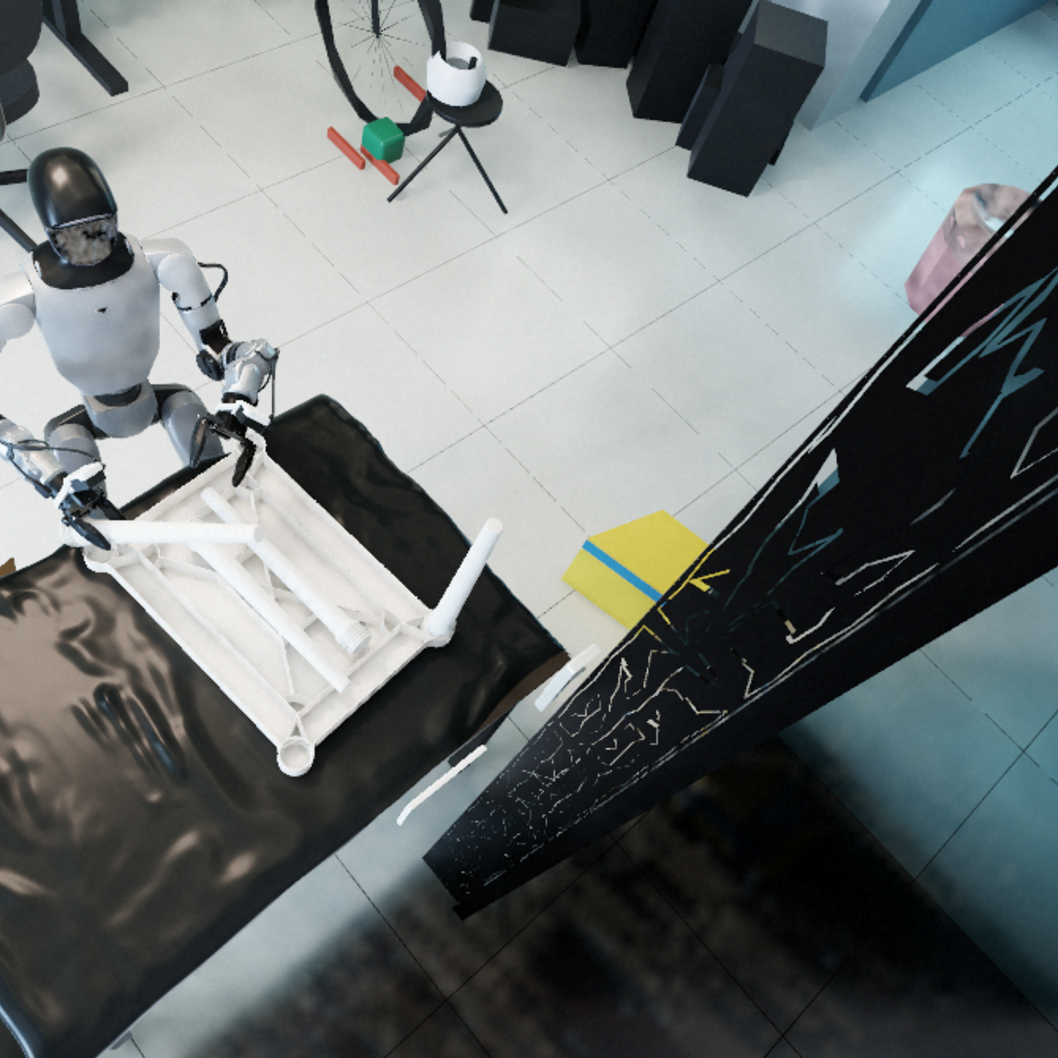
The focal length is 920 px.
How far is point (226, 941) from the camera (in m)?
1.43
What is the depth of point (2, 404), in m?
2.63
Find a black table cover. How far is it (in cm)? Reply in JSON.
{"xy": [22, 780], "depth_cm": 147.6}
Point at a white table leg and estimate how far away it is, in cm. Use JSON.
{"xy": [214, 533], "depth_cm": 140.0}
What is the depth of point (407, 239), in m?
3.17
